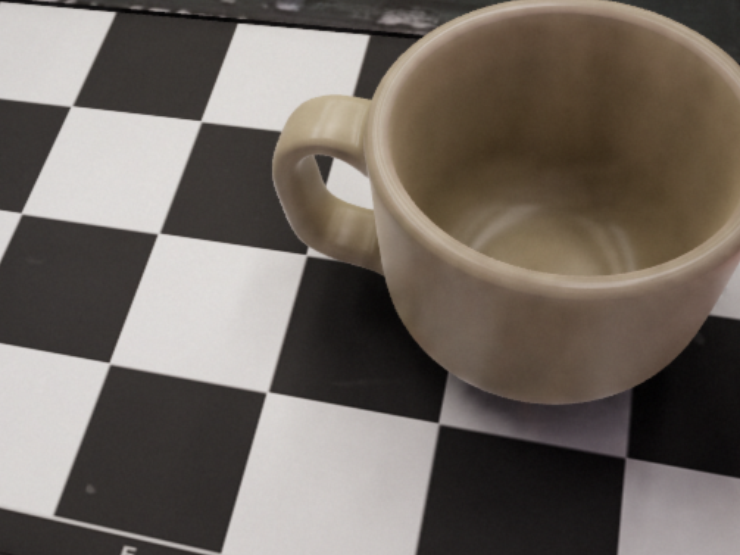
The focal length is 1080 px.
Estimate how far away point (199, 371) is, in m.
0.23
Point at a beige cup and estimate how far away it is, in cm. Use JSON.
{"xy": [540, 276], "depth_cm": 16.6}
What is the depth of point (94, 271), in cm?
24.8
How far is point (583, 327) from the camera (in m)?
0.17
